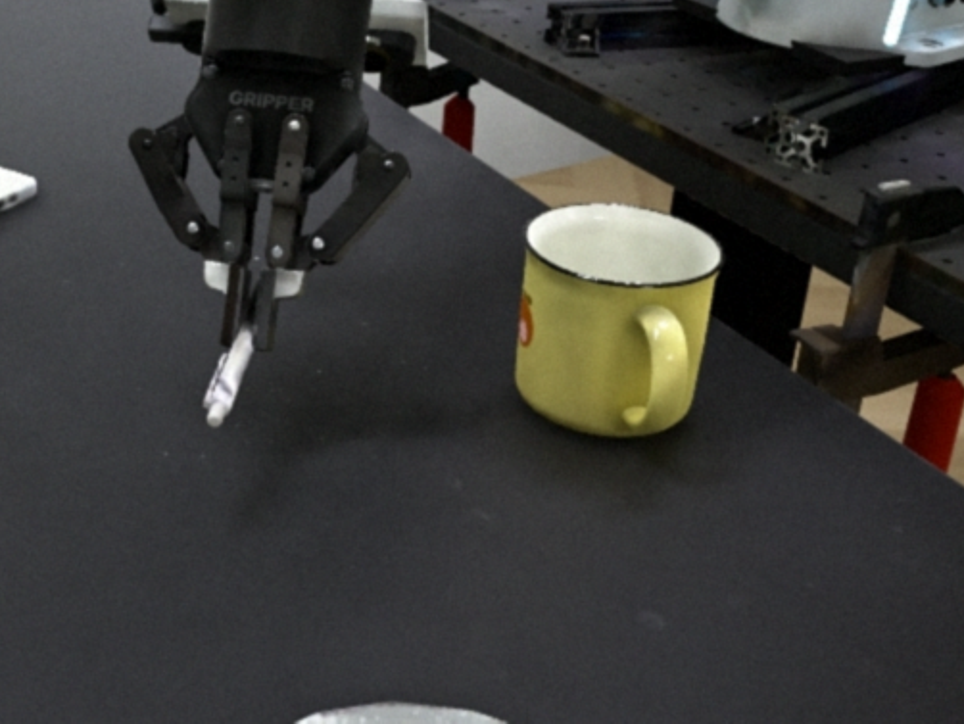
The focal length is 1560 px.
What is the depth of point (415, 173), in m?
1.053
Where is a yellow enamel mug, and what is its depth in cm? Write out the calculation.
Position in the image: (575, 331)
Edge pixels: (520, 314), (706, 324)
Size in pixels = sqrt((706 - 520)^2 + (324 - 314)^2) = 186 px
Physical size ≈ 8.6 cm
Depth = focal length * physical size / size in pixels = 1560 * 8.6 / 186 = 72.1 cm
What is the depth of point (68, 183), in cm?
101.7
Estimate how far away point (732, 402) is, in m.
0.783
